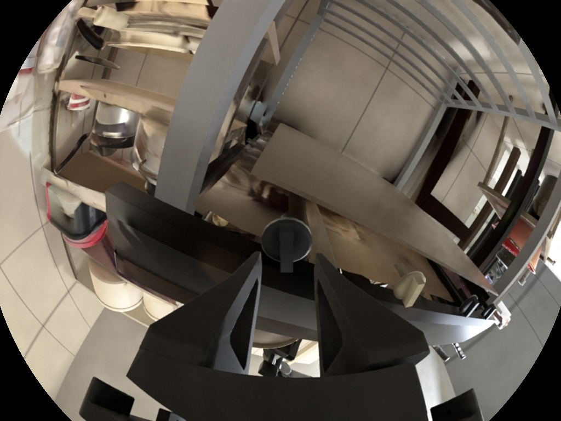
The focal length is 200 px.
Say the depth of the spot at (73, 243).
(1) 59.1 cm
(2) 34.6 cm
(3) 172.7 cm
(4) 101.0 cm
(1)
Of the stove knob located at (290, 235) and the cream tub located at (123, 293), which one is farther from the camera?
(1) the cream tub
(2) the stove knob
(1)
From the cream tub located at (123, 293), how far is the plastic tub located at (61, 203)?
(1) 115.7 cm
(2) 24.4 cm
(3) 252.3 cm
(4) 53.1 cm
(4)
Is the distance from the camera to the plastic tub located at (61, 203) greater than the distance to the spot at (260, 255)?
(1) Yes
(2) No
(1)
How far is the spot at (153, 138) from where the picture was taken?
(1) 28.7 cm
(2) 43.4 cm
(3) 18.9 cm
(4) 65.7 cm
(2)
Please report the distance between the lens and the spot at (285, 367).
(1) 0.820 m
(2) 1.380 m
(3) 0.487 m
(3)
